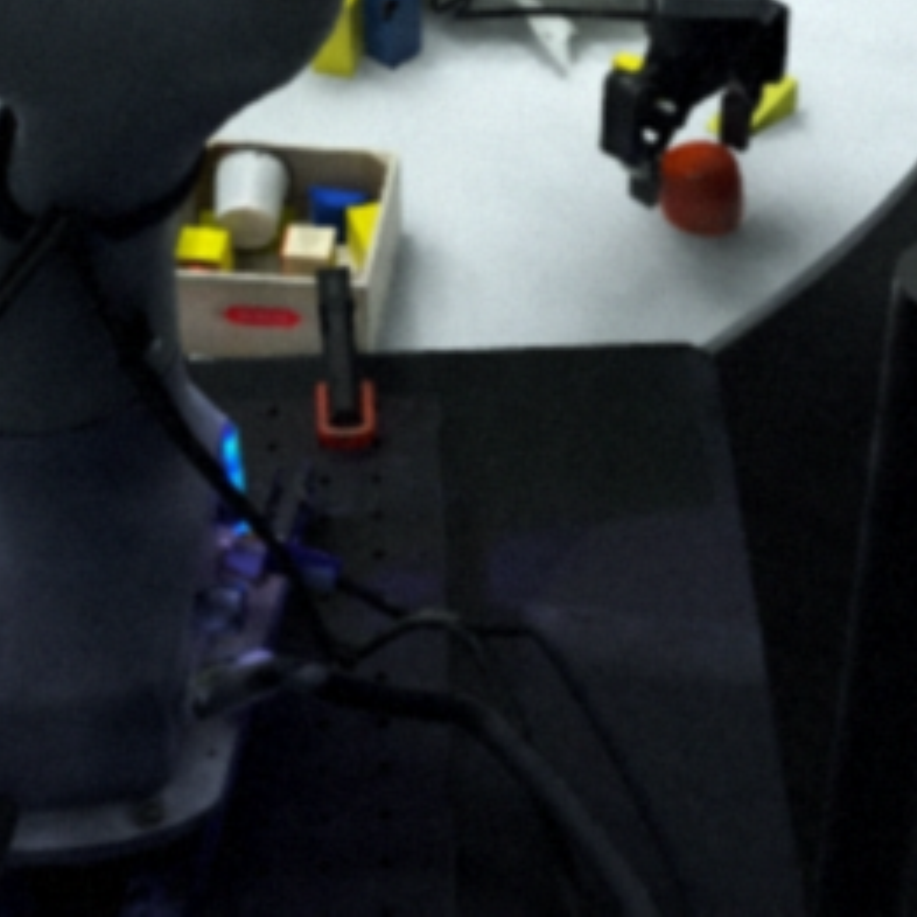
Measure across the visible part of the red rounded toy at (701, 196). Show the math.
Actual size: about 6.2 cm
Endpoints: (701, 140), (701, 234)
Size in pixels = 234 - 140 = 94 px
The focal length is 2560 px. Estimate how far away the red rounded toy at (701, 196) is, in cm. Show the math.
Distance = focal length * actual size / size in pixels = 2560 * 6.2 / 94 = 168.9 cm
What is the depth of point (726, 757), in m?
1.141
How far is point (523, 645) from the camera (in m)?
1.184
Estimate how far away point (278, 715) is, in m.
1.134
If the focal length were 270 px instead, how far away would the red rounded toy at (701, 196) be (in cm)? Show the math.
Distance = focal length * actual size / size in pixels = 270 * 6.2 / 94 = 17.8 cm
